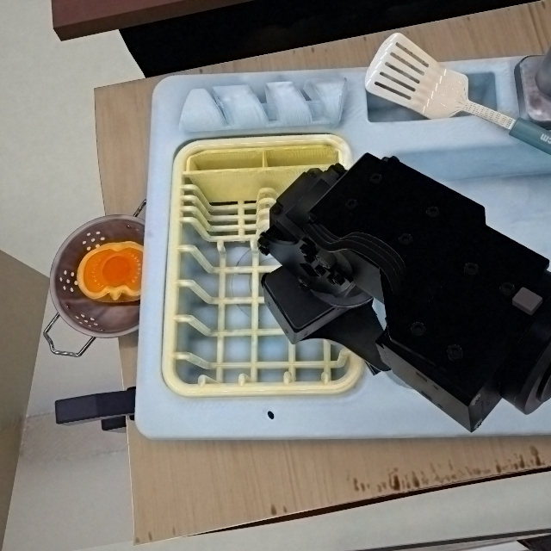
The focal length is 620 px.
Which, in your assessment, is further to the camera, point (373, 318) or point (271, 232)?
point (373, 318)

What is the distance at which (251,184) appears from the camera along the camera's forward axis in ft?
1.504

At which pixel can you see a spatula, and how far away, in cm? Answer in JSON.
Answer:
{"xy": [437, 103], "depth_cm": 45.5}

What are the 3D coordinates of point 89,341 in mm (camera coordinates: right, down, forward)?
(-141, 50, 468)

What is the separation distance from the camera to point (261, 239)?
257 millimetres

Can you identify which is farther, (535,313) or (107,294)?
(107,294)

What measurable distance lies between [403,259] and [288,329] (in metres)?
0.114

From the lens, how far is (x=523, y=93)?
17.22 inches

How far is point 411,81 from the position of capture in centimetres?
45.5

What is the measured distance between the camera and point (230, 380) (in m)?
0.458

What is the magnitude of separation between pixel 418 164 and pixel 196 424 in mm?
247

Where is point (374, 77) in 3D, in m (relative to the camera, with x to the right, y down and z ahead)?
(0.073, -0.145, 0.455)

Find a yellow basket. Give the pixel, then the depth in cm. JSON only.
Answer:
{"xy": [255, 168], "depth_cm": 44.2}

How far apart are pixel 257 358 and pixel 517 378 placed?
307mm

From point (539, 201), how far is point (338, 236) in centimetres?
34.1

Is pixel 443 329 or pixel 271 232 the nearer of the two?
pixel 443 329

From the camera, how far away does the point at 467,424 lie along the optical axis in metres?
0.179

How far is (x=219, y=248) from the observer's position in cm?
47.2

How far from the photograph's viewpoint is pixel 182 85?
18.56 inches
